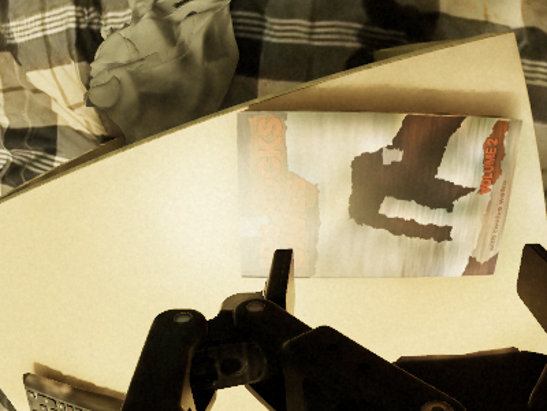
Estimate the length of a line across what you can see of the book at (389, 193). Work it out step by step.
Actual size: about 16.9 cm
Edges: (237, 193), (511, 193)
Apparent size = 511 - 237 = 274 px
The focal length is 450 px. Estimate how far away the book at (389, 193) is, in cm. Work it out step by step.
Distance = focal length * actual size / apparent size = 450 * 16.9 / 274 = 27.8 cm
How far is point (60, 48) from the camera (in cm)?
62.9
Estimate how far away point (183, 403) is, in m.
0.081
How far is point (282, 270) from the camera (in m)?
0.136
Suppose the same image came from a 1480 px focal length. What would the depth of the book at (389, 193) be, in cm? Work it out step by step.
Distance = focal length * actual size / apparent size = 1480 * 16.9 / 274 = 91.3 cm
